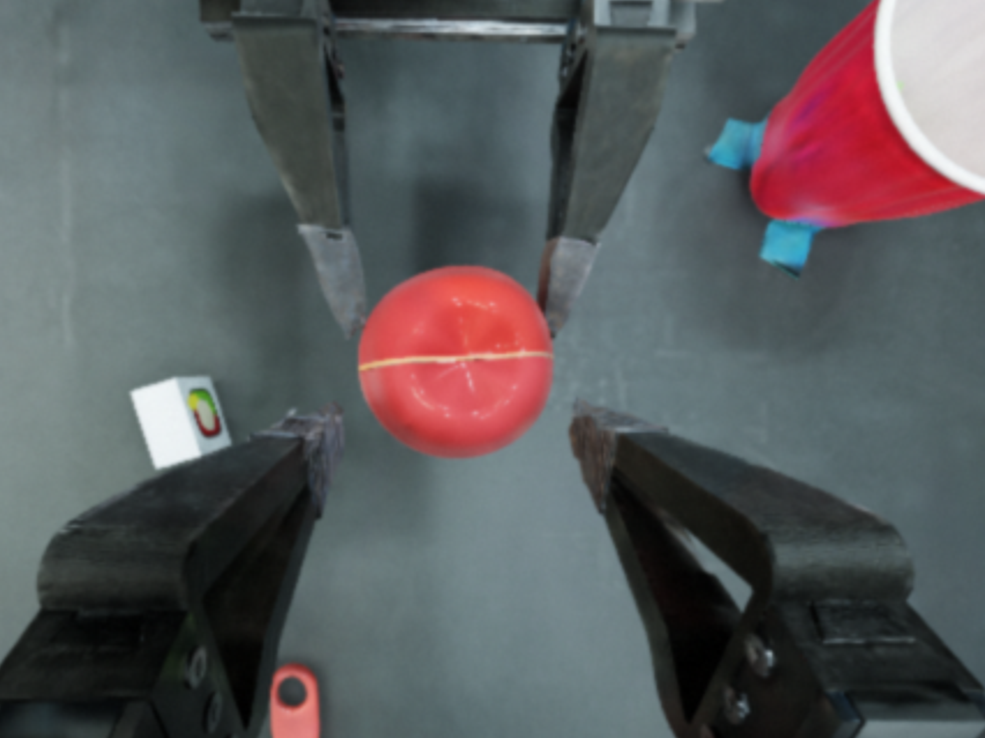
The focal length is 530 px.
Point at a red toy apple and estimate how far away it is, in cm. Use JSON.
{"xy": [498, 306], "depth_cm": 12.5}
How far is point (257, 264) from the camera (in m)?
0.27
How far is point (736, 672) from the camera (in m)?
0.08
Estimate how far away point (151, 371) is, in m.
0.27
